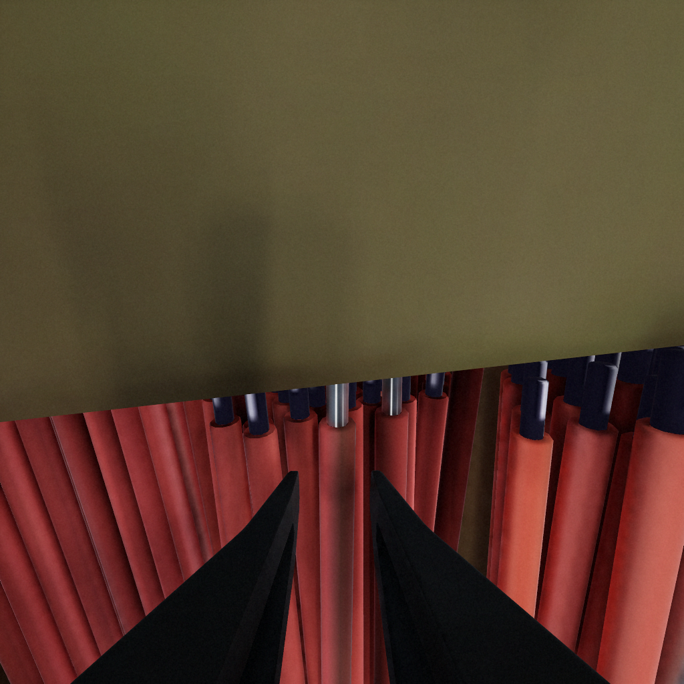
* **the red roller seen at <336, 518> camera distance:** 0.113 m
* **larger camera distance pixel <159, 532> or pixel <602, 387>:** pixel <159, 532>
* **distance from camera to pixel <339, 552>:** 0.117 m
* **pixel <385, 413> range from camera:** 0.122 m
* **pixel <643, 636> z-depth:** 0.091 m
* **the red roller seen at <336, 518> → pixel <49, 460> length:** 0.171 m
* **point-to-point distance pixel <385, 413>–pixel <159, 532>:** 0.167 m
